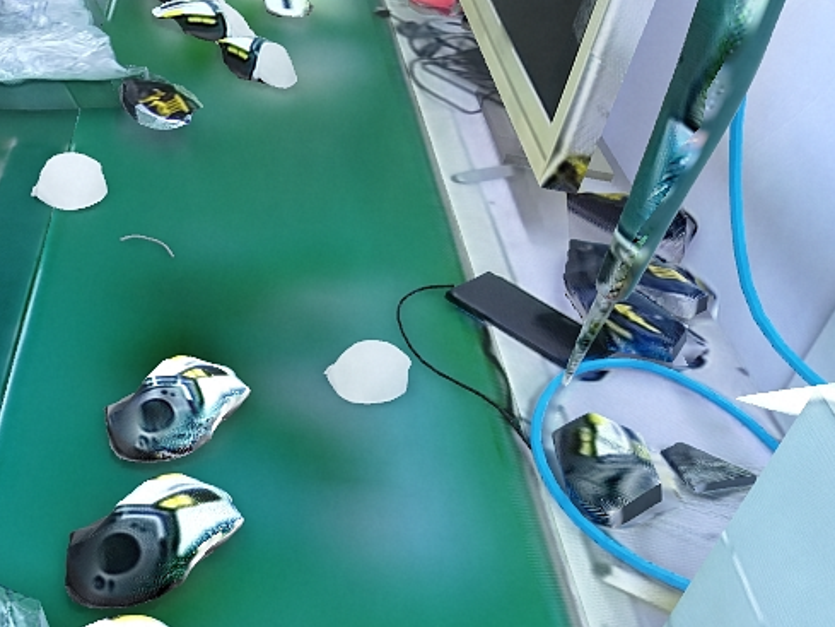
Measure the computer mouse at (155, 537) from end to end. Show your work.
Actual size ~ 12.6 cm
Edges: (70, 597), (223, 490)
Size in the image = sqrt((223 - 70)**2 + (597 - 490)**2) = 187 px
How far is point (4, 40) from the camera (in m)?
1.049
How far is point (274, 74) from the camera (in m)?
1.224
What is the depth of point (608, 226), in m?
1.096
